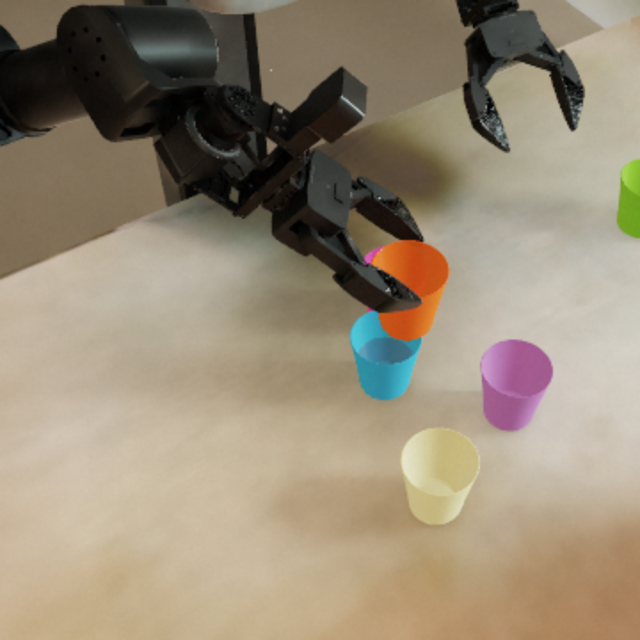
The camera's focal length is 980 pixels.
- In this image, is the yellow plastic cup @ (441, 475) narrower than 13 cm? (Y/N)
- Y.
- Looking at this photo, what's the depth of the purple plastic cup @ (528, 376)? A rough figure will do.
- 111 cm.
